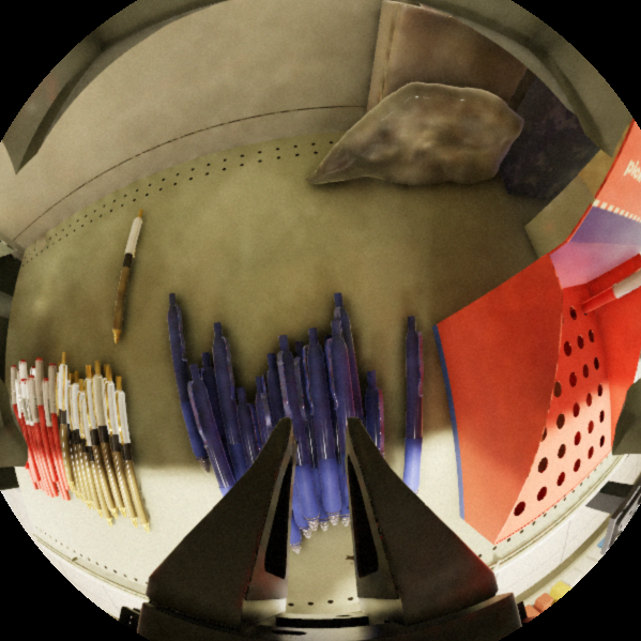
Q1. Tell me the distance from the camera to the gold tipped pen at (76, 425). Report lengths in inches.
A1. 5.8

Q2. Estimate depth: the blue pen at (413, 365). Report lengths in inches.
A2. 6.5

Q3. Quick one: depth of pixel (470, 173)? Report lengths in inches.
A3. 8.1

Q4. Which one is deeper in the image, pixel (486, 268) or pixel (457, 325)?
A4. pixel (486, 268)

